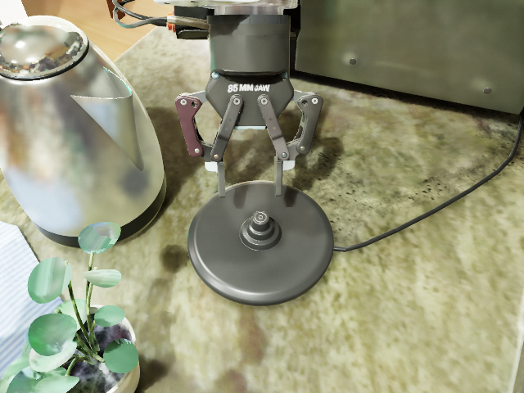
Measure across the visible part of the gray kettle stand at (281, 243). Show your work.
Actual size ≈ 15.8 cm
Opposite edges: (187, 243), (333, 243)
Size in pixels = 333 - 187 = 146 px
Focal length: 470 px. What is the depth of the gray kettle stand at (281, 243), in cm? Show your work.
Depth = focal length · actual size / size in pixels = 470 · 15.8 / 146 = 50.9 cm
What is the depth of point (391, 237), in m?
0.523
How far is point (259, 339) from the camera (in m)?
0.448
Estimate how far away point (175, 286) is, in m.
0.483
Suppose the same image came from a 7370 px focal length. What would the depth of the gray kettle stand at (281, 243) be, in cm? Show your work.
Depth = focal length · actual size / size in pixels = 7370 · 15.8 / 146 = 797.6 cm
